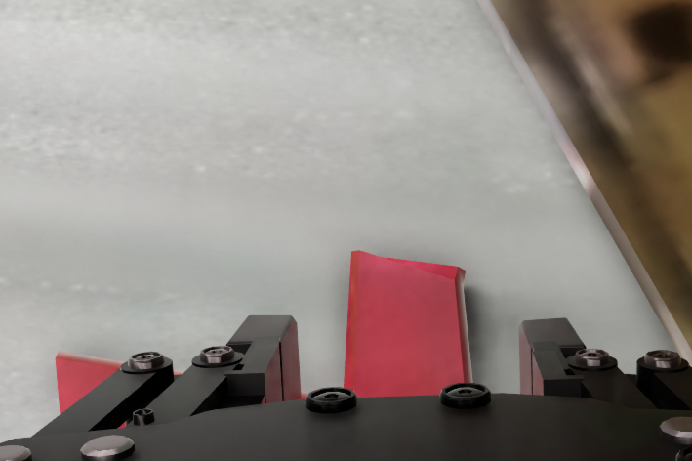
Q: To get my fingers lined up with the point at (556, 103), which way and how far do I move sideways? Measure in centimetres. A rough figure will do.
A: 3 cm right.
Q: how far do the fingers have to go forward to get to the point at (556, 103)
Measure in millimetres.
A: Approx. 42 mm.
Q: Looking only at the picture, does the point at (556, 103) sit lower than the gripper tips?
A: No.
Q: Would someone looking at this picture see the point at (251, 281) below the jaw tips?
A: No.
